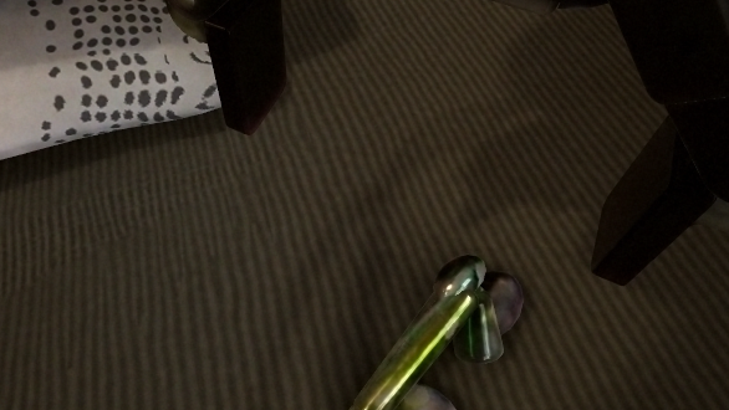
Input: Depth reading at the shiny toy seen at (394, 399) (cm)?
Output: The camera is 23.5 cm from the shiny toy seen at (394, 399).
Input: How far is the spot at pixel (184, 82) located from the spot at pixel (712, 154) (cm)?
Output: I'd say 26.6 cm.
Input: which of the spot at pixel (330, 93) and the spot at pixel (184, 82) does the camera see from farther away
Output: The spot at pixel (330, 93).
Input: How far away does the spot at pixel (263, 359) sit from the point where this was shot (cm)?
Output: Around 26.2 cm.
Input: Which is nearest the camera out of the spot at pixel (475, 305) and the spot at pixel (712, 154)?
Output: The spot at pixel (712, 154) is closer to the camera.
